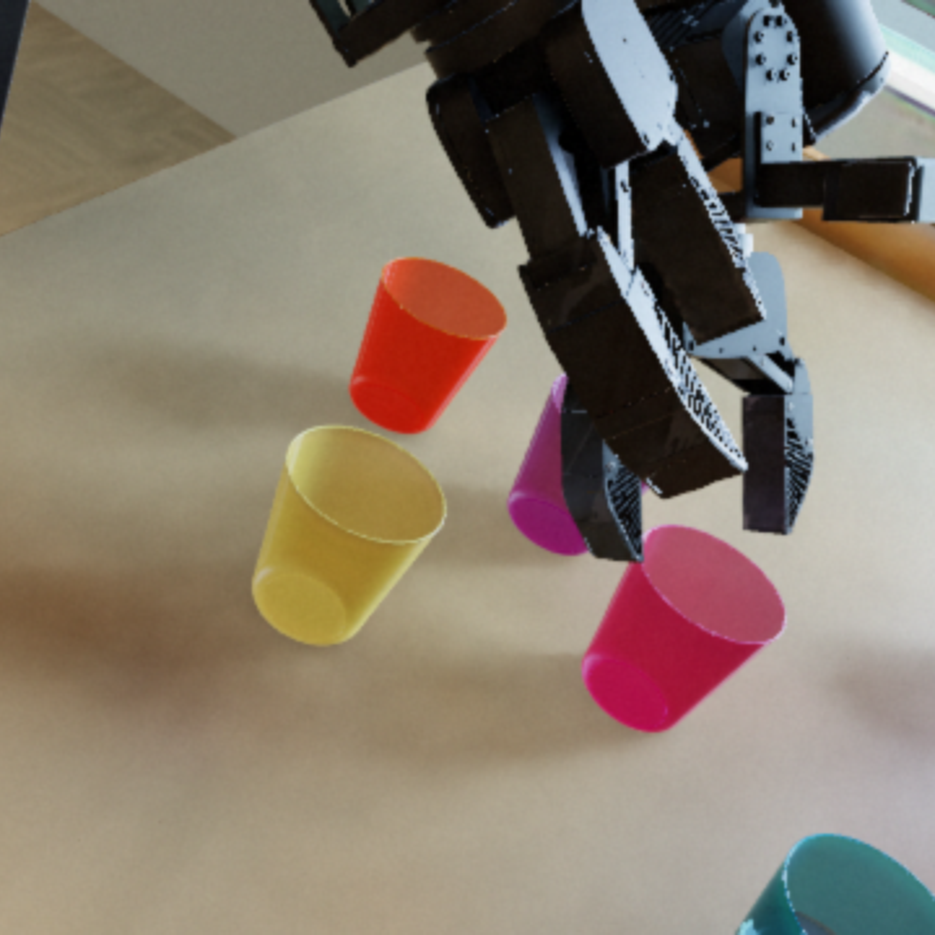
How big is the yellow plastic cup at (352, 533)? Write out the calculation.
Physical size ≈ 10.3 cm
Edges: (322, 646), (379, 434)
Size in pixels = sqrt((379 - 322)^2 + (646 - 434)^2) = 220 px
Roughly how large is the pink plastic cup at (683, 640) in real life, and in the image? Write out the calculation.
Physical size ≈ 10.4 cm
Edges: (638, 731), (731, 545)
Size in pixels = sqrt((731 - 638)^2 + (731 - 545)^2) = 208 px
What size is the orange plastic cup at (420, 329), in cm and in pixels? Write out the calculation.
Physical size ≈ 10.4 cm
Edges: (359, 412), (463, 273)
Size in pixels = sqrt((463 - 359)^2 + (412 - 273)^2) = 174 px
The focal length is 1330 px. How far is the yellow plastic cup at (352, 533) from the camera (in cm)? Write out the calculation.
Depth = focal length * physical size / size in pixels = 1330 * 10.3 / 220 = 62.3 cm
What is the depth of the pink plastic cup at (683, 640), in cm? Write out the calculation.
Depth = focal length * physical size / size in pixels = 1330 * 10.4 / 208 = 66.5 cm
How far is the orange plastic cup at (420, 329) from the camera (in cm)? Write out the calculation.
Depth = focal length * physical size / size in pixels = 1330 * 10.4 / 174 = 79.5 cm
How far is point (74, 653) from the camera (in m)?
0.58
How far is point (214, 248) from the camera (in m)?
0.89
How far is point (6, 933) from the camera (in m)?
0.47
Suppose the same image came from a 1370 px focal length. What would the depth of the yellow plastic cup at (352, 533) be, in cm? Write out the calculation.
Depth = focal length * physical size / size in pixels = 1370 * 10.3 / 220 = 64.1 cm
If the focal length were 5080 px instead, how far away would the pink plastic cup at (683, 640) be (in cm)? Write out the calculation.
Depth = focal length * physical size / size in pixels = 5080 * 10.4 / 208 = 254.0 cm
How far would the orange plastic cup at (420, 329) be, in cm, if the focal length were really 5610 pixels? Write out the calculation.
Depth = focal length * physical size / size in pixels = 5610 * 10.4 / 174 = 335.3 cm
